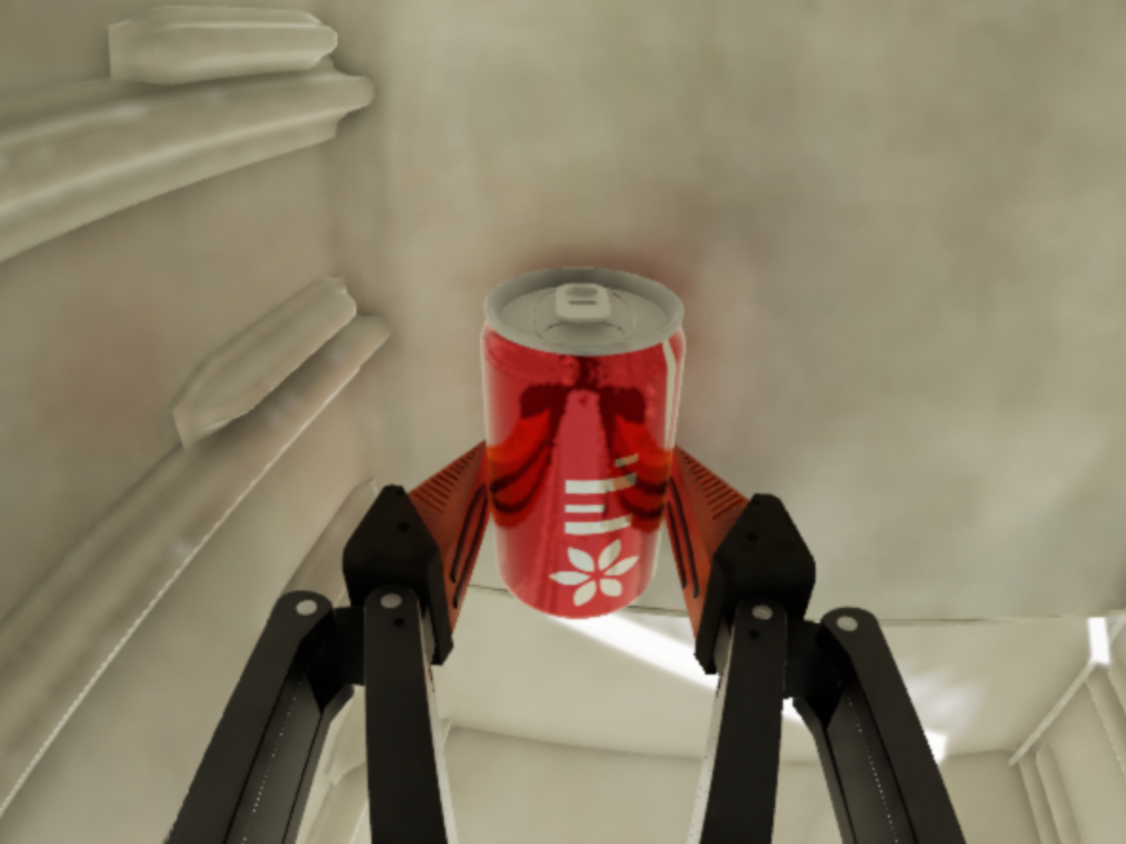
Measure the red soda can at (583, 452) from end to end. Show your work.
Real span ≈ 10.8 cm
Edge pixels: (583, 266), (583, 619)
Span in the image = 619 - 266 = 353 px
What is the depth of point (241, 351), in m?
0.16
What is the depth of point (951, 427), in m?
0.22
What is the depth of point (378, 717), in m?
0.10
